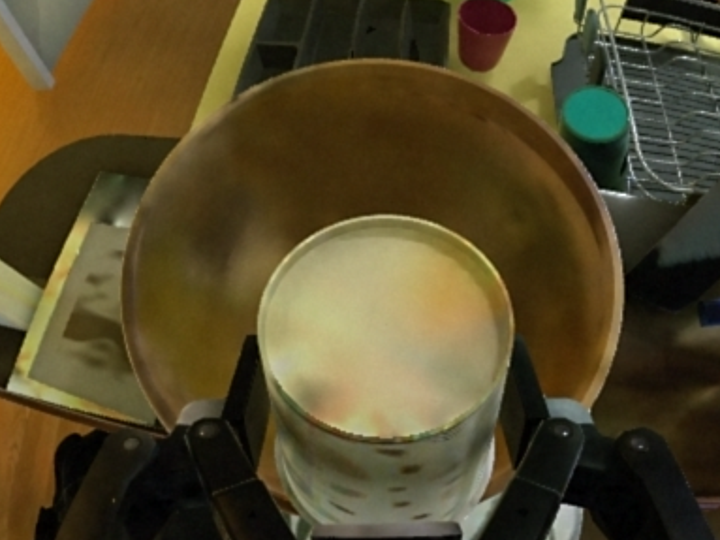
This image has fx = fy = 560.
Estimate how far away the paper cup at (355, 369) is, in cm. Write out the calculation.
True size ~ 5.6 cm
Edges: (265, 372), (509, 366)
Size in the image = sqrt((509 - 265)**2 + (372 - 366)**2) = 244 px
Distance from the camera = focal length * true size / size in the image = 560 * 5.6 / 244 = 12.9 cm
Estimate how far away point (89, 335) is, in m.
0.402
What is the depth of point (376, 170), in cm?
40.5
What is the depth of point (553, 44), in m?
0.743
